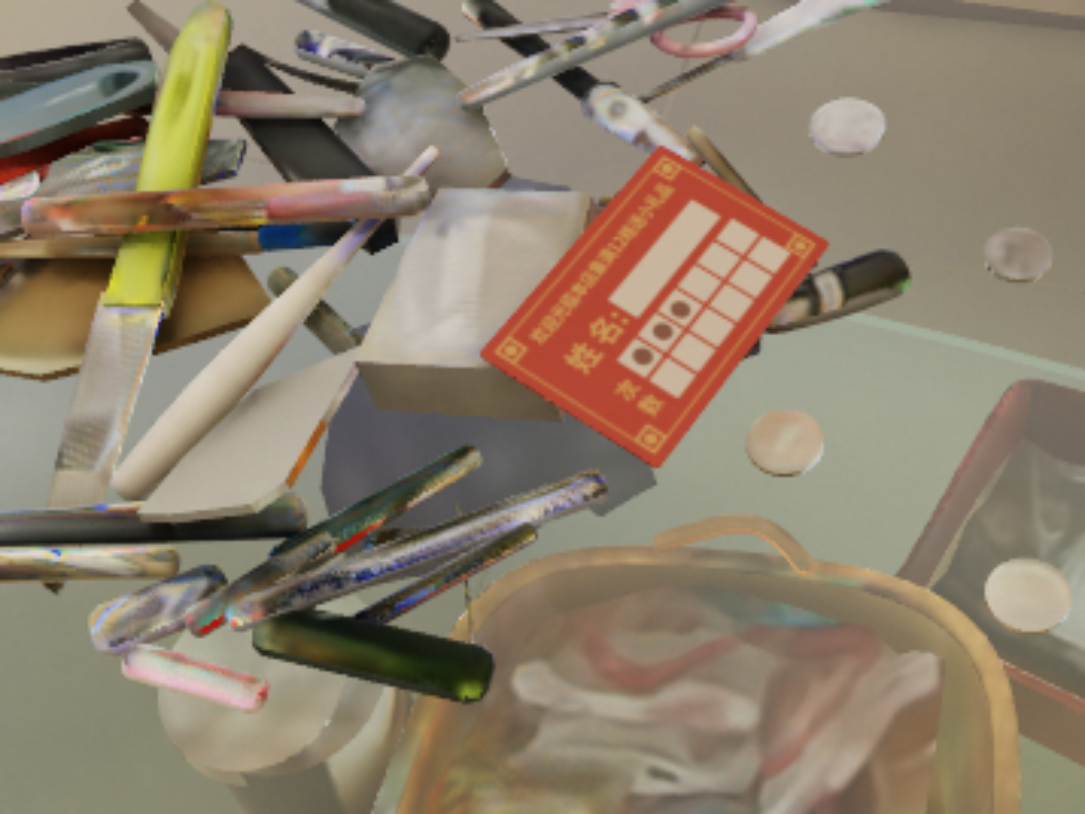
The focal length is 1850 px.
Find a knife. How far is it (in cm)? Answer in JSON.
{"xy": [92, 417], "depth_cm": 51.3}
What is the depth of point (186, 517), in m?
0.466
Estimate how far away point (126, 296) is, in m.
0.525
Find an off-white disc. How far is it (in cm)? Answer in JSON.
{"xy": [1040, 602], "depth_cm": 43.6}
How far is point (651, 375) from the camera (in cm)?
47.4
